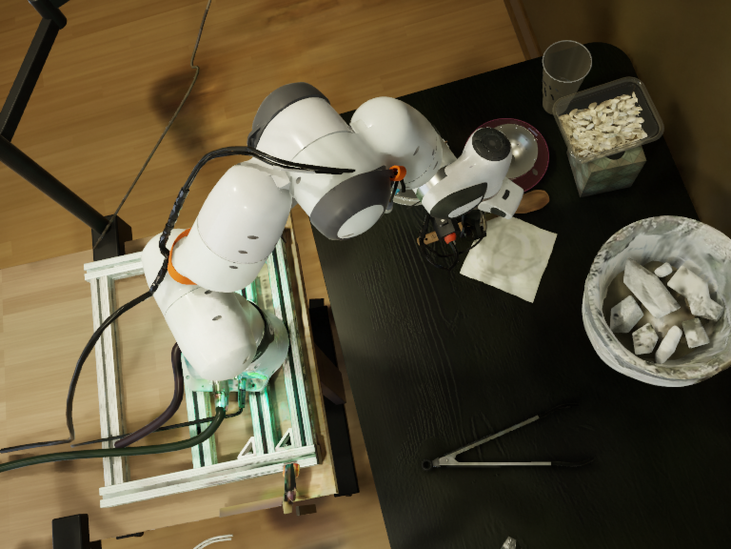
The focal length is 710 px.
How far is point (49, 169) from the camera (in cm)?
252.9
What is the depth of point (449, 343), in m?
1.490
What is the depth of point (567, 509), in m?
1.373
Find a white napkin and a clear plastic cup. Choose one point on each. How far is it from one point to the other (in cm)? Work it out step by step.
White napkin: pixel (517, 249), depth ≈ 153.0 cm
Clear plastic cup: pixel (576, 66), depth ≈ 151.8 cm
Difference in the image plane ≈ 40.7 cm
Depth difference = 153.0 - 151.8 = 1.2 cm
Total distance = √(difference in the image plane² + depth difference²) = √(40.7² + 1.2²) = 40.7 cm
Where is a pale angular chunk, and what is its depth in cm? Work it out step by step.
Pixel: (630, 315)
Edge pixels: (615, 305), (631, 327)
Size in the image = √((631 - 615)² + (327 - 305)²) = 27 px
True size ≈ 4.7 cm
Depth = focal length · true size / size in the image = 710 · 4.7 / 27 = 123.6 cm
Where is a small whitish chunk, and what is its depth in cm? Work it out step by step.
Pixel: (676, 333)
Edge pixels: (658, 364), (678, 327)
Size in the image = √((678 - 658)² + (364 - 327)²) = 42 px
True size ≈ 7.2 cm
Depth = focal length · true size / size in the image = 710 · 7.2 / 42 = 121.7 cm
